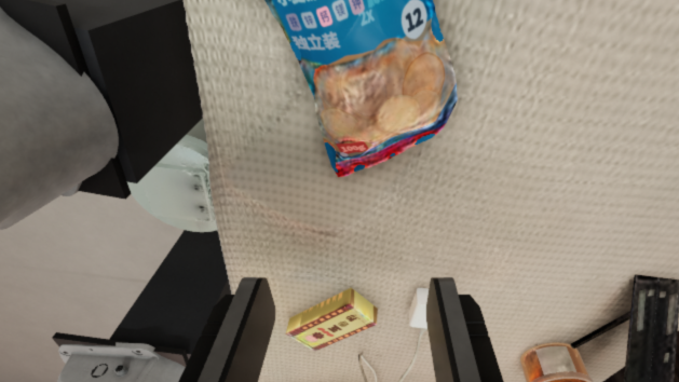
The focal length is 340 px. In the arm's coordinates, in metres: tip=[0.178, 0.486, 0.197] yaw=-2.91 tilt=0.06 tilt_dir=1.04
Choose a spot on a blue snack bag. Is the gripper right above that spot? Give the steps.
Blue snack bag: pixel (369, 48)
Where the gripper would land: (371, 106)
Error right in the image: about -0.001 m
Error up in the image: about 0.036 m
Image right, in the arm's axes = (cos(yaw), sin(yaw)) = (cos(-2.91), sin(-2.91)) = (-0.973, -0.230)
Image up, in the arm's axes = (-sin(yaw), cos(yaw)) = (0.230, -0.973)
Move = error right * image right + error up * image up = -0.001 * (-0.973, -0.230) + 0.036 * (0.230, -0.973) = (0.009, -0.035) m
Target = tip + move = (0.178, 0.486) + (0.009, -0.035) = (0.187, 0.451) m
Distance to move = sqrt(0.009^2 + (-0.035)^2) = 0.036 m
Lined up (within 0.02 m)? 0.036 >= 0.02, so no
